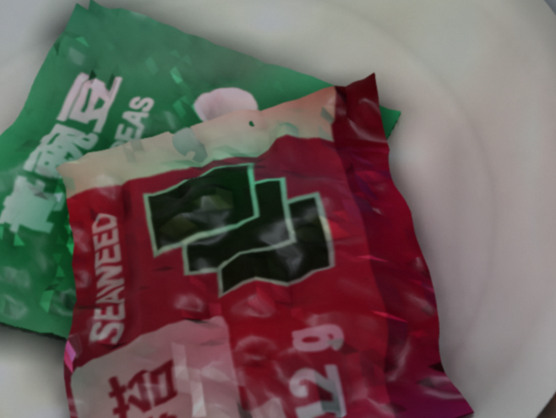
camera to the red snack packet near x=181, y=261 distance pls
Answer: About 959 mm
How far off is the spot at x=488, y=256 from whoever took this picture?
Answer: About 968 mm
What's the z-distance of the spot at x=163, y=75 from the camera?
Answer: About 1001 mm
distance from camera to the spot at x=63, y=77?
Answer: About 1009 mm
What's the range from the camera to the spot at x=57, y=88?
Answer: About 1008 mm
depth of the spot at x=60, y=92
Answer: About 1007 mm
